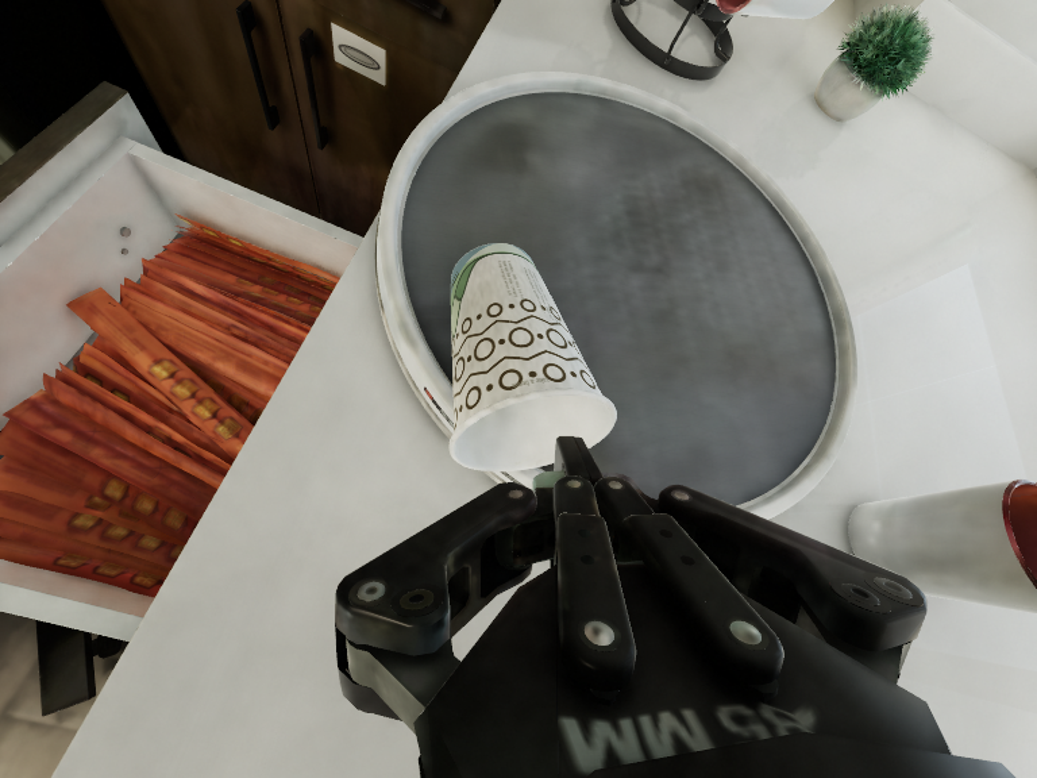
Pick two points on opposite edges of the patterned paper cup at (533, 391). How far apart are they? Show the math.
Real size ≈ 12.5 cm
Opposite edges: (532, 468), (535, 266)
Size in pixels = √((535 - 532)² + (468 - 266)²) = 202 px
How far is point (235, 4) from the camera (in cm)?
69.7
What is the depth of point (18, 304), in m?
0.318
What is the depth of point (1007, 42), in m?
0.683
